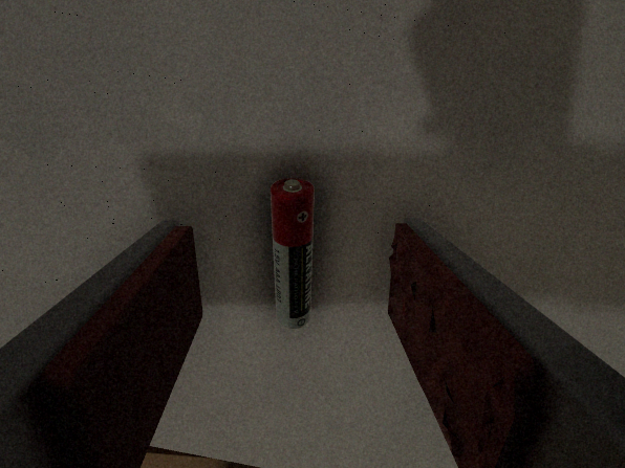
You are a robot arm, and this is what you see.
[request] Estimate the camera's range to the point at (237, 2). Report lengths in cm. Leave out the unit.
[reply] 6.7
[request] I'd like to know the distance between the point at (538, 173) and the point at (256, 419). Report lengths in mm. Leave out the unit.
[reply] 135
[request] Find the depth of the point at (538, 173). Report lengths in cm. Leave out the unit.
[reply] 9.1
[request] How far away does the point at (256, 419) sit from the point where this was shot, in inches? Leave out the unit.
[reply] 5.8
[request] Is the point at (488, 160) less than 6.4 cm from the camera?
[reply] no
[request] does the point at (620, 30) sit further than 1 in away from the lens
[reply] yes
